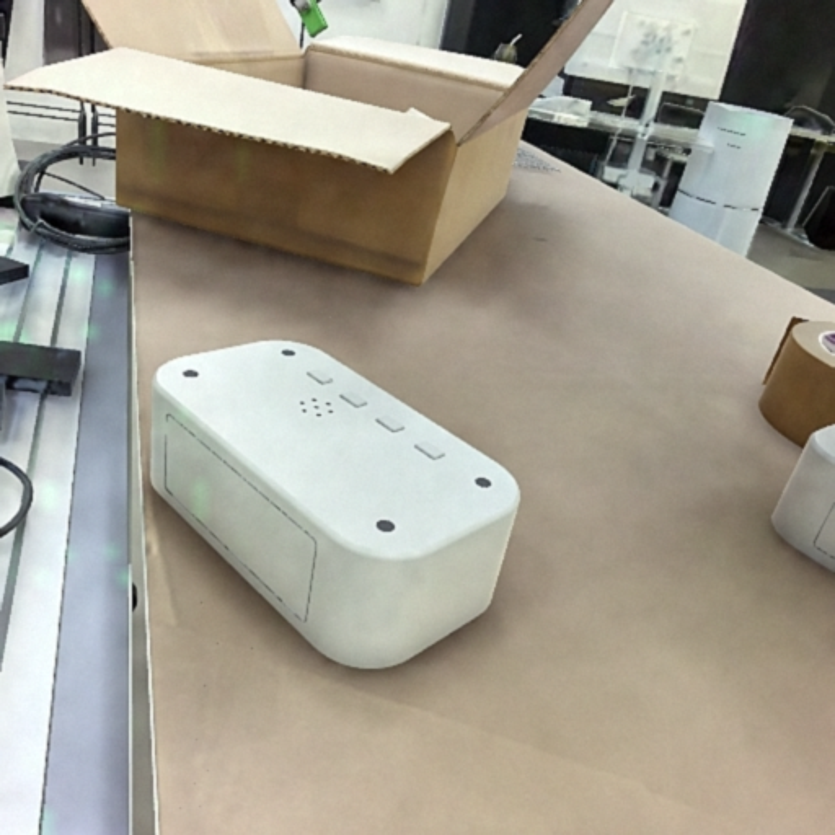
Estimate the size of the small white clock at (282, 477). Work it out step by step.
Actual size ≈ 13.7 cm
Opposite edges: (151, 393), (487, 607)
Size in the image = sqrt((487 - 151)^2 + (607 - 393)^2) = 398 px
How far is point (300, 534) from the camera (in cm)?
23.1
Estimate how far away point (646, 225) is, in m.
0.863
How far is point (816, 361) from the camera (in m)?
0.418
